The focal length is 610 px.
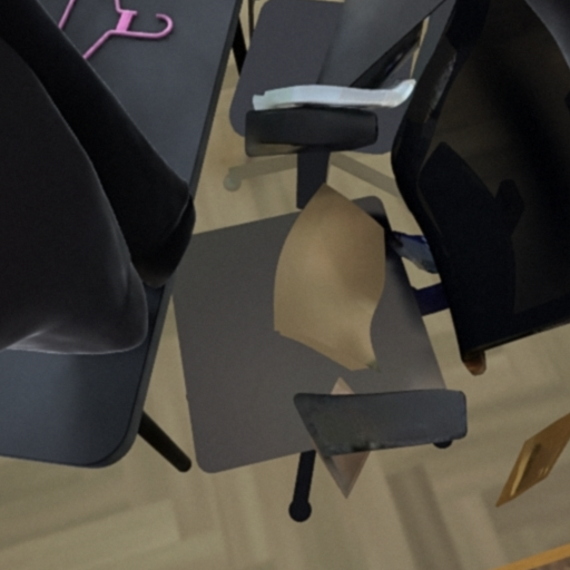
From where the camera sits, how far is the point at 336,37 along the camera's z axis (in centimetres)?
139.9

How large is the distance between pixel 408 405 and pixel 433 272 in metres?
0.344

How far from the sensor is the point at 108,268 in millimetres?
645

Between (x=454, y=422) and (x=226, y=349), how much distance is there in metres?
0.451

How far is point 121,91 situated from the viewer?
101.6 cm

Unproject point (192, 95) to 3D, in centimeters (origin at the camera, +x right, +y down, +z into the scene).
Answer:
(-15.1, -30.9, 100.3)

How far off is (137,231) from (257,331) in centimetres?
43.4

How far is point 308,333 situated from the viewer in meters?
0.973

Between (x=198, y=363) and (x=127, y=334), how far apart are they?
383 mm

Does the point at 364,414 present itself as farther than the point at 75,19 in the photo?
No

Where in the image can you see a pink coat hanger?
(128, 15)

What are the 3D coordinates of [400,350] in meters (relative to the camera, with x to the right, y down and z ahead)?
(0.209, 0.118, 1.093)

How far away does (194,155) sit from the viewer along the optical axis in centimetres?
94.8

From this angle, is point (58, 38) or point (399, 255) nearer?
point (58, 38)

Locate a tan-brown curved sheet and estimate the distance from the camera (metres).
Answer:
(343, 283), 1.014 metres

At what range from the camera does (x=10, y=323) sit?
1.771 ft

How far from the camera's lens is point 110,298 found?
67.0cm

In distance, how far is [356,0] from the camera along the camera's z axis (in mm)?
1382
